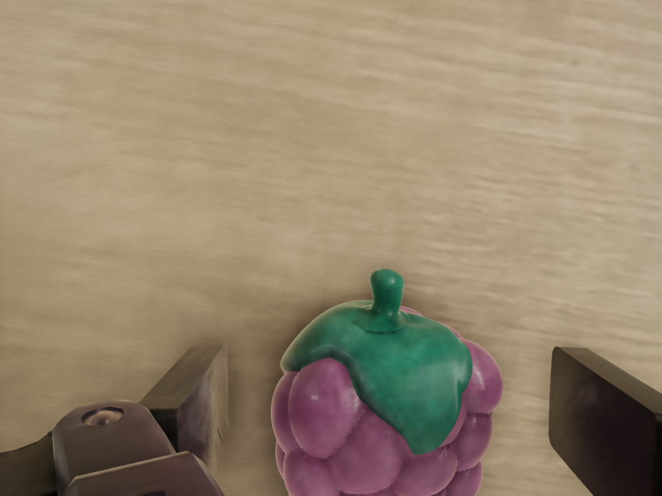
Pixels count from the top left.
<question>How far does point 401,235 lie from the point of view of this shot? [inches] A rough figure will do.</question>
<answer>5 in</answer>
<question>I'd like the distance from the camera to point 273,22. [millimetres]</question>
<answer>131 mm</answer>
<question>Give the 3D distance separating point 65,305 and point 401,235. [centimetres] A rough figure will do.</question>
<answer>9 cm</answer>
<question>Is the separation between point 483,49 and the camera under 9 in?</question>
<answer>Yes</answer>
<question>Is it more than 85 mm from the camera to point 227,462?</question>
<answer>Yes</answer>
